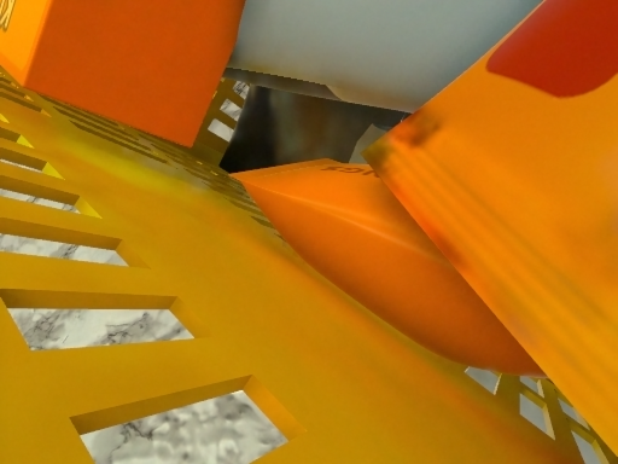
Which is at a greater distance from the camera, the spot at pixel <199, 444> or the spot at pixel <105, 338>? Reply in plain English.
The spot at pixel <105, 338> lies farther out.
How far is the spot at pixel <482, 340> away from the spot at pixel <509, 133>? Round it. Reply in plain English.
Straight line: 5 cm.
Does the spot at pixel <182, 45> lie farther from the camera than the spot at pixel <116, 128>?
no
The spot at pixel <482, 340> — depth? Round it. Reply in plain English.
Close to 8 cm.
Compute the norm of the vector from the spot at pixel <182, 45> to the spot at pixel <105, 338>. Round it. Reply in plain English.
They're about 29 cm apart.
If I'm looking through this camera, how far away is the spot at pixel <509, 133>? Round it. Reply in plain English.
The camera is 6 cm from the spot at pixel <509, 133>.
